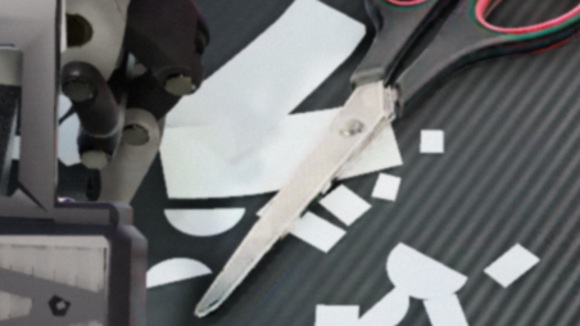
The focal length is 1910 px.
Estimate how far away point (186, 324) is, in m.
0.521
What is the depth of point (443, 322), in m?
0.513
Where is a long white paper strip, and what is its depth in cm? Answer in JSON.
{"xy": [245, 90], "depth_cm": 57.5}
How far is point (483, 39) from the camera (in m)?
0.573
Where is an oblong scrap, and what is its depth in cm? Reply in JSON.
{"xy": [507, 271], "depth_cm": 52.4}
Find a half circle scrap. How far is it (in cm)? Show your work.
Pixel: (413, 272)
Endpoints: (387, 259), (452, 293)
Span in pixels = √((452 - 387)² + (293 - 259)²) = 73 px
True span ≈ 2.1 cm
Distance = focal length × true span / span in pixels = 1910 × 2.1 / 73 = 54.9 cm
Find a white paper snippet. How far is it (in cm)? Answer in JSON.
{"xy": [354, 207], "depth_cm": 54.2}
